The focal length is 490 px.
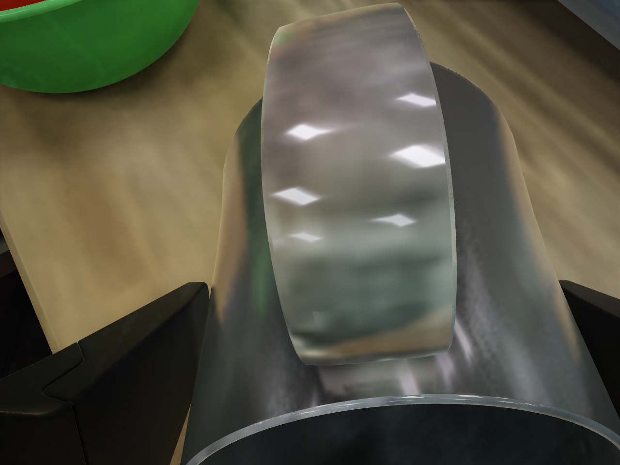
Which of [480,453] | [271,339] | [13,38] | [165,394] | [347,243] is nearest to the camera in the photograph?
[347,243]

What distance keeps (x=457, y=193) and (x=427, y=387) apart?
3.7cm

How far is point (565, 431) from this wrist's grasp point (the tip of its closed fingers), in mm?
44

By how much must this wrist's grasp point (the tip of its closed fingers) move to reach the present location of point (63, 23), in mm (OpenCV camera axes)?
(-87, -79, 37)

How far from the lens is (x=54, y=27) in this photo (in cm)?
14.8

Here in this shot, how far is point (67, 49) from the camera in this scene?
164 mm

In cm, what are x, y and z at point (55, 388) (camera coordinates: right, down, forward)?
(-3.2, 2.0, 6.2)

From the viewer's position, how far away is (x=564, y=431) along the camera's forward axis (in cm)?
9.0

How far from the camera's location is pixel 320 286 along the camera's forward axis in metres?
0.043

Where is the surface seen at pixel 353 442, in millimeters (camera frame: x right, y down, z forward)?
(10, 50, 117)

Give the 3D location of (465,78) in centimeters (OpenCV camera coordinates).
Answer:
(3.4, -3.4, 10.8)

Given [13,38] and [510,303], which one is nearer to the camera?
[510,303]

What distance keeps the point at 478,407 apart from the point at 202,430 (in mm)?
72

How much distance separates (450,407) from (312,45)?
96 millimetres

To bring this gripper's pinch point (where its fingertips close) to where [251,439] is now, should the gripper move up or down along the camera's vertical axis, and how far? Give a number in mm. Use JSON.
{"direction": "down", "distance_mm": 28}

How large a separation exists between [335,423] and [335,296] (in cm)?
8.7

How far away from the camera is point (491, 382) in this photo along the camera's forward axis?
0.054 meters

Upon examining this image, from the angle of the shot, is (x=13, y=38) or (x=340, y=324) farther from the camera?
(x=13, y=38)

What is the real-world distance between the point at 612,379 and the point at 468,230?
0.041 metres

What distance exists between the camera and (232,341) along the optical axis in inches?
2.77

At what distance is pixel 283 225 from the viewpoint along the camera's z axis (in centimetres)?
4.1

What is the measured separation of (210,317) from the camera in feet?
0.280

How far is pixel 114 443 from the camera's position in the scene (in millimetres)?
69

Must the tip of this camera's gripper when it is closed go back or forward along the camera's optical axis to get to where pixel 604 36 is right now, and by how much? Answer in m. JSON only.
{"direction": "forward", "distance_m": 0.071}

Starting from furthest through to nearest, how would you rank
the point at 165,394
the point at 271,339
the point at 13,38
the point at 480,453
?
the point at 13,38 → the point at 480,453 → the point at 165,394 → the point at 271,339

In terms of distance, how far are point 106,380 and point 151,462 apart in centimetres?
2.3

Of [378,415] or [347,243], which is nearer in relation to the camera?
[347,243]
